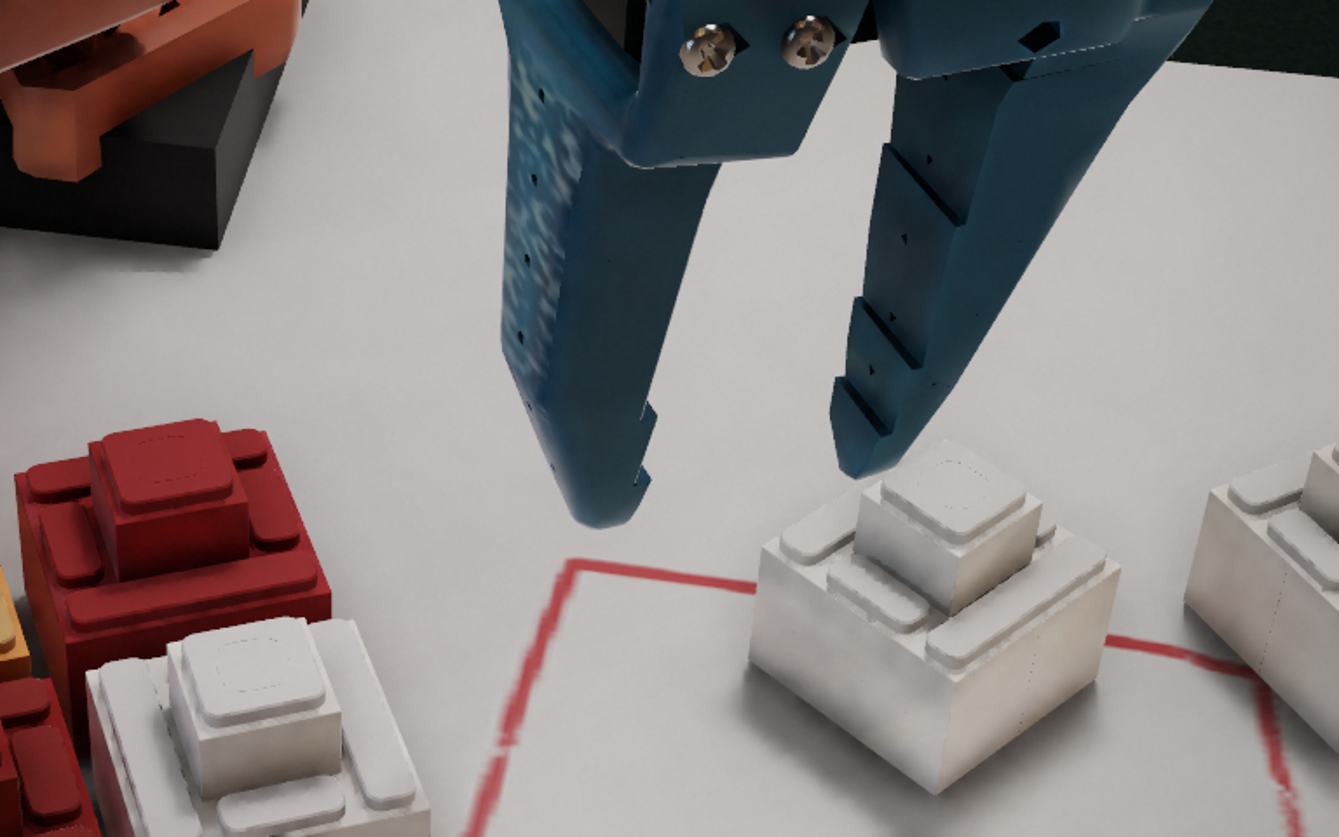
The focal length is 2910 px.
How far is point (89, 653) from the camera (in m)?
0.340
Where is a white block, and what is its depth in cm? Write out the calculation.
Location: (968, 647)
Endpoints: (809, 516), (1063, 702)
Size in pixels = √((1063 − 809)² + (702 − 516)²) = 315 px
Actual size ≈ 4.0 cm
Depth = focal length × actual size ÷ size in pixels = 2910 × 4.0 ÷ 315 = 37.0 cm
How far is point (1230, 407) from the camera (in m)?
0.421
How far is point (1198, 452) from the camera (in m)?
0.412
